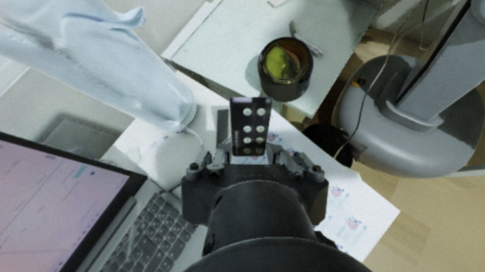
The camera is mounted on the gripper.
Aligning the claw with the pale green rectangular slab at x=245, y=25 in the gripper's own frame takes 0.1 cm right and 22.8 cm up.
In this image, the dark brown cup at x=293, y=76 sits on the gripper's right.
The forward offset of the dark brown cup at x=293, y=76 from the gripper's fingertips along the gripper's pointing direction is 9.8 cm.
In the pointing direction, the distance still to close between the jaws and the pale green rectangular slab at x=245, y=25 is 30.6 cm.
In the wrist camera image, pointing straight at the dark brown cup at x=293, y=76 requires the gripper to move up.
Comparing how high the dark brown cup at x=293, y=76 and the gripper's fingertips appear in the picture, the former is higher.
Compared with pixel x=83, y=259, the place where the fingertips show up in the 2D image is higher.
